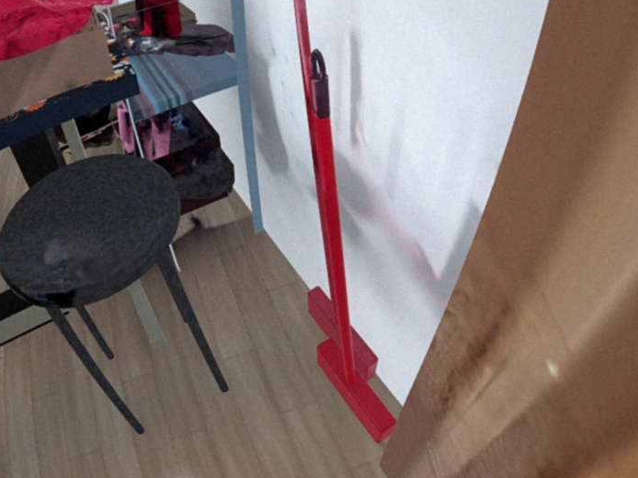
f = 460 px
3D distance between the navy patterned cloth at pixel column 83, row 100 and the surface at column 36, row 295 (inches): 13
shallower of the round stool at pixel column 123, row 233 and the red pole at pixel column 348, row 385: round stool
deeper of the navy patterned cloth at pixel column 83, row 100 and the surface at column 99, row 159: surface at column 99, row 159
the surface at column 371, row 373 vs the surface at column 35, row 237 depth delta (inches): 17
viewer distance to the surface at column 34, row 263 (inches): 26
